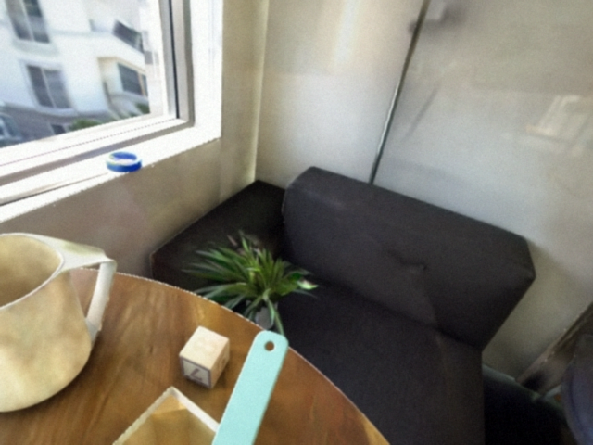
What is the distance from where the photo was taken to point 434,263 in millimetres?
1116

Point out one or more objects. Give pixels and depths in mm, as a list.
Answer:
- potted plant (258, 290): 1003 mm
- small wooden cube (203, 369): 248 mm
- teal scoop (258, 375): 194 mm

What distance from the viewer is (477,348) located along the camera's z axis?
118.6 centimetres

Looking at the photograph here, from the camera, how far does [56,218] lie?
2.571 feet

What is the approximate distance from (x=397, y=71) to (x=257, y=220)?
76.0 centimetres

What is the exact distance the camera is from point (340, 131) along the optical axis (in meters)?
1.34

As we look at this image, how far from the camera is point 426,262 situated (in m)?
1.12

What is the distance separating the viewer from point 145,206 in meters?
1.04

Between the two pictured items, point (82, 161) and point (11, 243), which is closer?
point (11, 243)

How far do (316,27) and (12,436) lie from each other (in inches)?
52.99

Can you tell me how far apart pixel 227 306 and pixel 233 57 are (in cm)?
88.6

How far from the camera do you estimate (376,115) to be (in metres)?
1.25

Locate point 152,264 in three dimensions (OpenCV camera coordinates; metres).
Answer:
(-0.482, 0.141, 1.062)

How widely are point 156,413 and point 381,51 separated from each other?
126.0cm

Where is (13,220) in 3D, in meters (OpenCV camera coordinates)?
(-0.621, -0.005, 0.697)

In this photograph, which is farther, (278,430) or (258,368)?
(278,430)

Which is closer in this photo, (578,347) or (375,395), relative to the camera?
(375,395)

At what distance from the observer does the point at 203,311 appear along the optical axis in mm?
325
